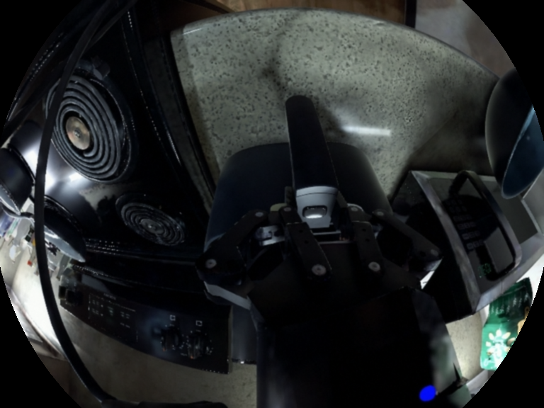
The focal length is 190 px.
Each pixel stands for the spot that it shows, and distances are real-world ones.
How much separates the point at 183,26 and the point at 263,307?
28.7 cm

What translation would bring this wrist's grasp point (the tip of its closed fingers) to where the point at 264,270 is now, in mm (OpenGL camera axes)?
(-49, -139, -198)

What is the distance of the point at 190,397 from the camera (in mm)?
306

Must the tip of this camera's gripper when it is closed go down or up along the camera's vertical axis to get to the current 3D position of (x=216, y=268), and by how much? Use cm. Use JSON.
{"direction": "down", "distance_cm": 3.5}

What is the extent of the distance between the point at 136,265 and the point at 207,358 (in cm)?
34.3

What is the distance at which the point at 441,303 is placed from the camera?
175 mm

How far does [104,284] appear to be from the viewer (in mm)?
406

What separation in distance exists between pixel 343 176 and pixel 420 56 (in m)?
0.22

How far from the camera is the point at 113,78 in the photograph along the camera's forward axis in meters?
0.14

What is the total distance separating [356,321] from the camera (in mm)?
39

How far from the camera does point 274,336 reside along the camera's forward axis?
0.05 m

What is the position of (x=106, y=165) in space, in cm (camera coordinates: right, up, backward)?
(-25.9, 6.1, -21.9)

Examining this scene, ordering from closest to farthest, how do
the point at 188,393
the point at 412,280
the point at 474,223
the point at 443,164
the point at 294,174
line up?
the point at 412,280, the point at 294,174, the point at 474,223, the point at 443,164, the point at 188,393

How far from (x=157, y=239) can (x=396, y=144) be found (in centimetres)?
51.6

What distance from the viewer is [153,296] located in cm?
39.7

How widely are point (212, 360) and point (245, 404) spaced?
0.19m

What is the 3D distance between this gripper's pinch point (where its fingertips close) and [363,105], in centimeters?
17.0

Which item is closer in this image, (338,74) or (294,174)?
(294,174)

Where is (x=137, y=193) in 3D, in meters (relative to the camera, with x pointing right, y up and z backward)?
(-0.237, 0.018, -0.282)

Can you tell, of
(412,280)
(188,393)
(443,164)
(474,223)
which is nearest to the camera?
(412,280)

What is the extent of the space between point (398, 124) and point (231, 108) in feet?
0.83

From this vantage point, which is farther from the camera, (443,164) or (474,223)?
(443,164)

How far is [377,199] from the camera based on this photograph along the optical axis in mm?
192

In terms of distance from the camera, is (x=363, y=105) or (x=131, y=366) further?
(x=131, y=366)

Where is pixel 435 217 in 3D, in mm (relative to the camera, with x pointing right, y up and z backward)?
(244, -21, -213)

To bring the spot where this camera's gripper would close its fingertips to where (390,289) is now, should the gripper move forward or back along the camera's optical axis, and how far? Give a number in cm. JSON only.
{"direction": "back", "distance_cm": 10.4}

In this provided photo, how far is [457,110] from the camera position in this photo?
194 millimetres
